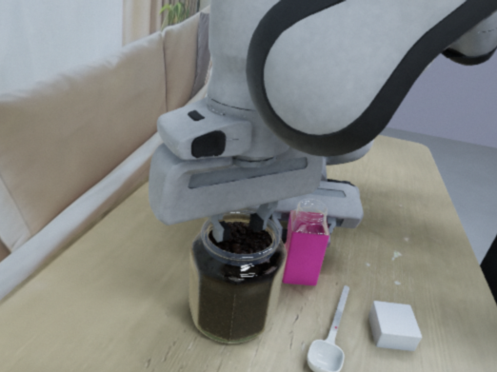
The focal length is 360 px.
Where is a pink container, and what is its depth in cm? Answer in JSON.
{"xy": [309, 252], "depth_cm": 52.9}
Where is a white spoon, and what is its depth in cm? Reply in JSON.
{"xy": [322, 360], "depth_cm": 45.3}
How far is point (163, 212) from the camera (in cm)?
33.8
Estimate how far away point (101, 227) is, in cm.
61.0
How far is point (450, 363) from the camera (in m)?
0.479
